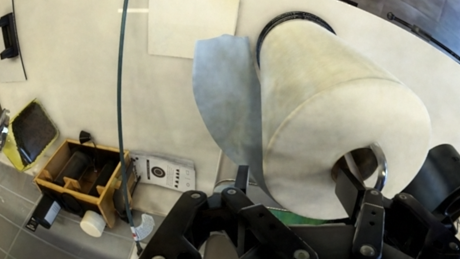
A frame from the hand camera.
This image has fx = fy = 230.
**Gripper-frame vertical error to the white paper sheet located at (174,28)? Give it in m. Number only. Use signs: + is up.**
0.171

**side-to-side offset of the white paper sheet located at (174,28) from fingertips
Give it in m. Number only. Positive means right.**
-0.190

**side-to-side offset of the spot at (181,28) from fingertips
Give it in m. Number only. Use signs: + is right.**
-0.173

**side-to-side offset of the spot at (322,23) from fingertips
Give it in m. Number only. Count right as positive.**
0.089

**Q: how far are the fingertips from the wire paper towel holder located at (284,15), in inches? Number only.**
12.3

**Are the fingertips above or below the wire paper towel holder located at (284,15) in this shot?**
below

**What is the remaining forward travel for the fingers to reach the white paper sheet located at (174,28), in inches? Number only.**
10.9

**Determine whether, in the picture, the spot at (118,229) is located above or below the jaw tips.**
below

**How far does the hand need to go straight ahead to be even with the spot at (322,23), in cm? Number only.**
24.5

